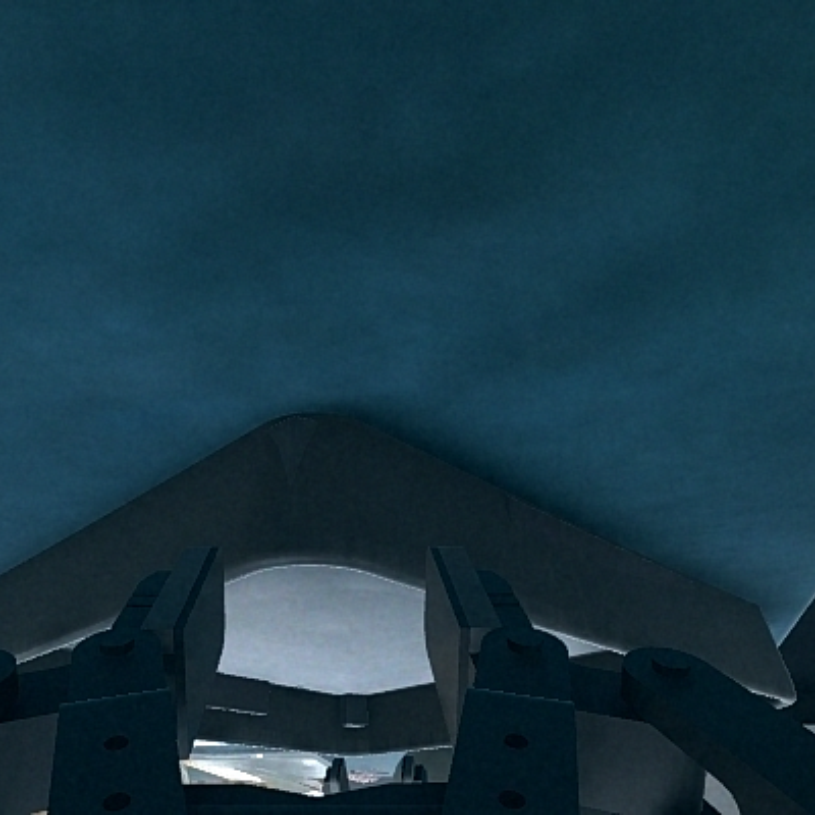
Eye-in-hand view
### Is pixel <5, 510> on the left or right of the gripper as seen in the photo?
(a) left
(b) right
a

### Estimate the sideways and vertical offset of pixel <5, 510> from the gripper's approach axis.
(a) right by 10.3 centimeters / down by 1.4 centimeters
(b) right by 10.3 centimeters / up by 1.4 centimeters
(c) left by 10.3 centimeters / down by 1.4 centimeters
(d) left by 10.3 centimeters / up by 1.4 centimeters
c

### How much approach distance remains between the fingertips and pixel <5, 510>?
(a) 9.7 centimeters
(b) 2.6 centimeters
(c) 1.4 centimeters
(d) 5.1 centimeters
a

